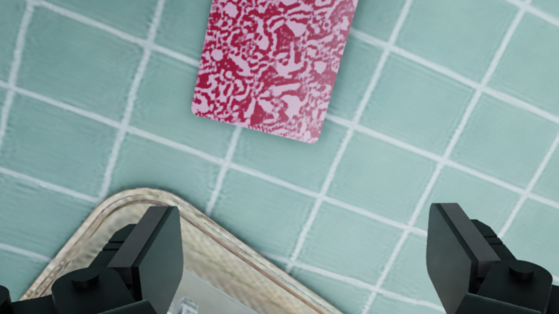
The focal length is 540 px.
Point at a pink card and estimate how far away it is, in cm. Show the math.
Position in the image: (249, 42)
Opposite edges: (210, 8), (346, 41)
Span in pixels = sqrt((346 - 210)**2 + (41 - 8)**2) = 140 px
Physical span ~ 5.7 cm
Depth = focal length * physical span / span in pixels = 540 * 5.7 / 140 = 22.0 cm
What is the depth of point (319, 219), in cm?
26.2
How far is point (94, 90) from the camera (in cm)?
23.0
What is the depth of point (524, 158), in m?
0.259
